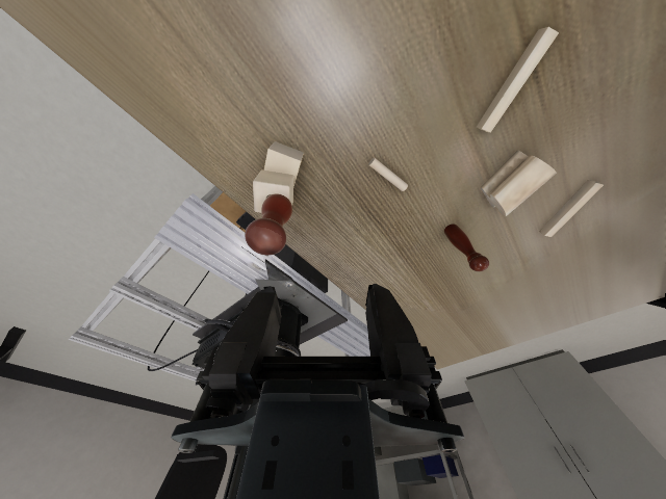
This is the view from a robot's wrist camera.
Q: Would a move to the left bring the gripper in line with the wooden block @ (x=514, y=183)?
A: No.
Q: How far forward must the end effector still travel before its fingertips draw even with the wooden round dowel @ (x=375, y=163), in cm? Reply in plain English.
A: The wooden round dowel @ (x=375, y=163) lies ahead of the gripper tips, along the gripper axis, by 13.7 cm.
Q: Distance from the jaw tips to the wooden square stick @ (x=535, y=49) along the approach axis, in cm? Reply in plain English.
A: The forward distance from the fingertips along the gripper's pointing direction to the wooden square stick @ (x=535, y=49) is 13.6 cm.
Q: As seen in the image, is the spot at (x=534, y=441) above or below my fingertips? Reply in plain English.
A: In the image, the spot at (x=534, y=441) is below the fingertips.
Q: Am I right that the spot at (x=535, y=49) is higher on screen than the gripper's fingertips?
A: Yes.
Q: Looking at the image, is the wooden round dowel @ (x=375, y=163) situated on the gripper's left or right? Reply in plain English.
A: In this image, the wooden round dowel @ (x=375, y=163) sits on the gripper's right.
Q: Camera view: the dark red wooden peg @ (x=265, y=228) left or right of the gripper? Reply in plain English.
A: Aligning the TCP with the dark red wooden peg @ (x=265, y=228) requires a shift to the left.
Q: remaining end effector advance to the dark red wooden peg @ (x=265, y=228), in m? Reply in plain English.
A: The approach depth from the fingertips to the dark red wooden peg @ (x=265, y=228) is about 0.033 m.
